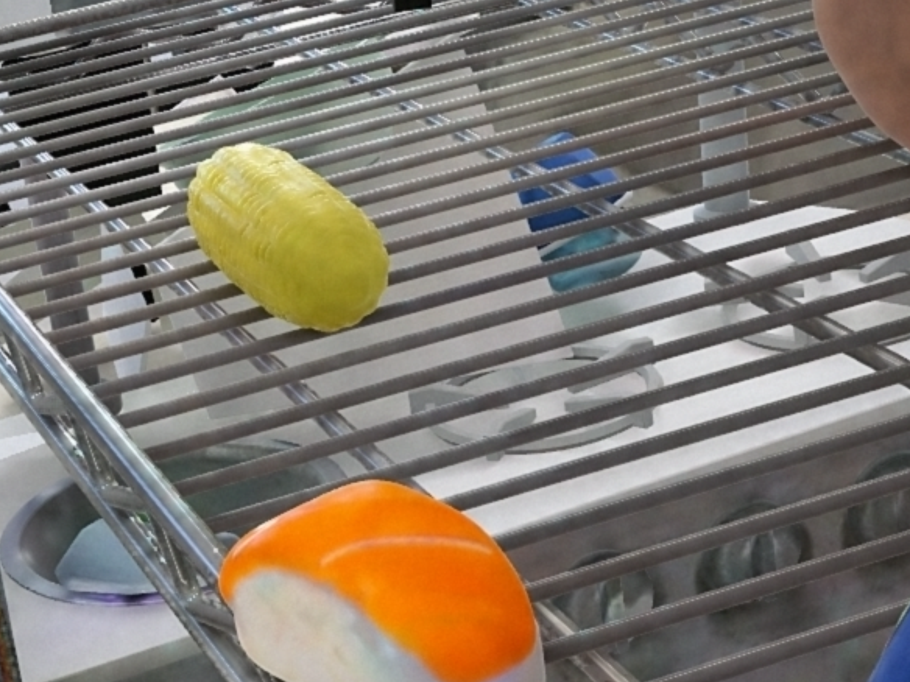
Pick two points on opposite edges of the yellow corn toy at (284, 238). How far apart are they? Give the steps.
Real size: about 3.1 cm
Opposite edges: (243, 289), (330, 185)
Size in the image = sqrt((330 - 243)^2 + (289 - 185)^2) = 136 px
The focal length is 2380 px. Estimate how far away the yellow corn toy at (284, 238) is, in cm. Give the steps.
Distance from the camera = focal length * real size / size in the image = 2380 * 3.1 / 136 = 54.2 cm
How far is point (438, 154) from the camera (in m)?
0.645
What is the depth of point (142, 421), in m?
0.510
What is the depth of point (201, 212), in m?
0.575
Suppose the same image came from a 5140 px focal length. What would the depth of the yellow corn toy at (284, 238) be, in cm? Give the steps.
Distance from the camera = focal length * real size / size in the image = 5140 * 3.1 / 136 = 117.2 cm
